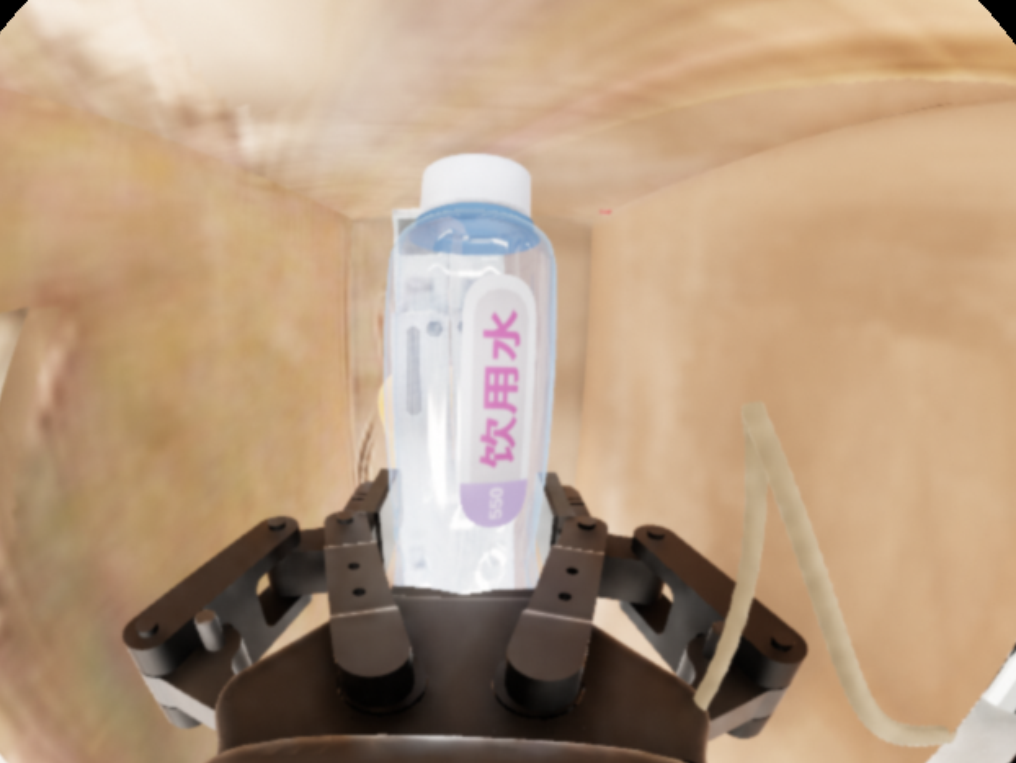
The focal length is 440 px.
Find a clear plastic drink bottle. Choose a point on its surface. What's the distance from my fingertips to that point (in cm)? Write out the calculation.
Where the fingertips would meet: at (467, 500), depth ≈ 15.6 cm
Clear plastic drink bottle: at (446, 307), depth ≈ 11.1 cm
Ahead = object depth − fingertip depth = 11.1 − 15.6 = -4.5 cm
Right of the fingertips ≈ -0.2 cm
Down from the fingertips ≈ -5.6 cm
Total distance = √(ahead² + right² + down²) = √((-4.5)² + (-0.2)² + (-5.6)²) = 7.2 cm
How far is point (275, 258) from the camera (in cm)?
15.2
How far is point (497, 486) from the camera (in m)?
0.118
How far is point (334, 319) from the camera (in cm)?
22.9
